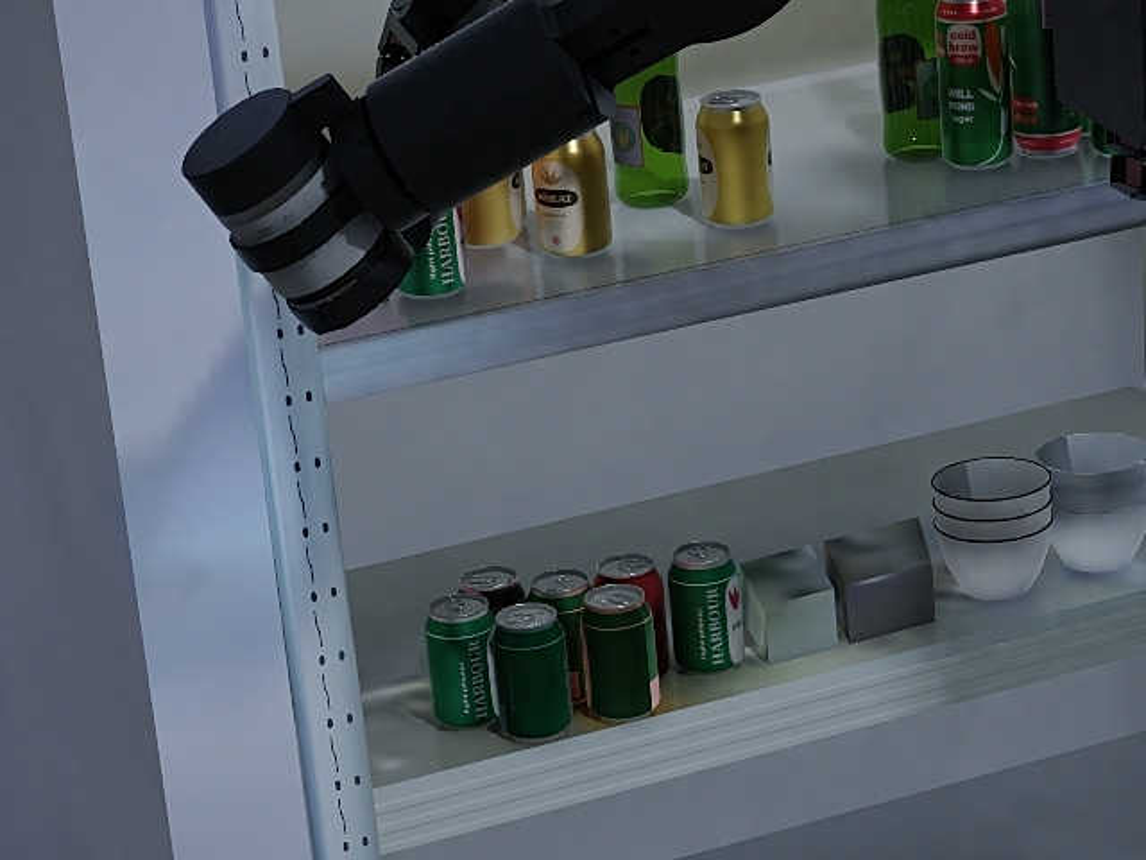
1. the can at (x=622, y=638), width
In m, please.
roughly 0.06 metres
2. What size is the can at (x=622, y=638) along its longest edge? In m, please.
roughly 0.13 metres
